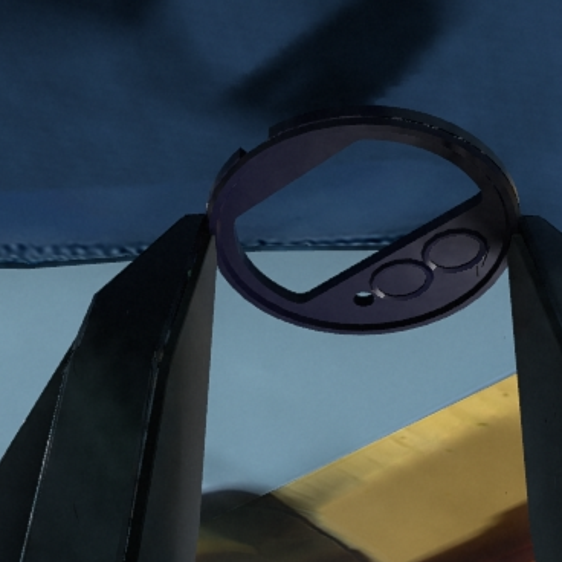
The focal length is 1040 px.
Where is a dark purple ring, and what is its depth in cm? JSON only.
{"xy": [396, 277], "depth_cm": 11.9}
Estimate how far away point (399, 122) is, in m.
0.102
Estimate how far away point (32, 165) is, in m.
0.139
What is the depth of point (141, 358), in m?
0.085
